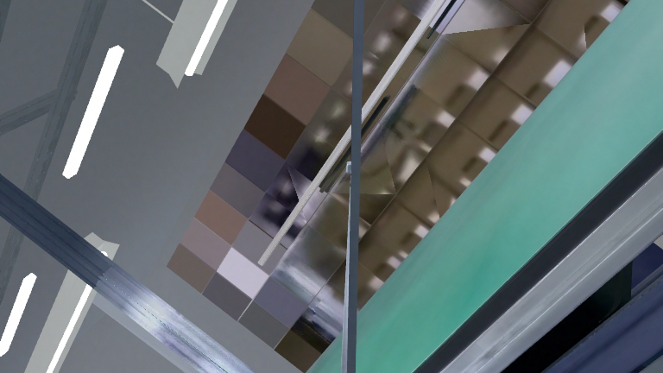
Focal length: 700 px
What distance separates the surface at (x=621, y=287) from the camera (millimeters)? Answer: 1394
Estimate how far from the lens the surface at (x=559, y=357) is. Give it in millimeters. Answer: 1445
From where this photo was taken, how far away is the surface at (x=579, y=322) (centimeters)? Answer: 139.9
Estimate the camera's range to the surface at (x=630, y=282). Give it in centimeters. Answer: 142.4
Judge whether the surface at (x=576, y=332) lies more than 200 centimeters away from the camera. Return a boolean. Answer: false
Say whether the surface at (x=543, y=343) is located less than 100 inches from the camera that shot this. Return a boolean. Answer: true
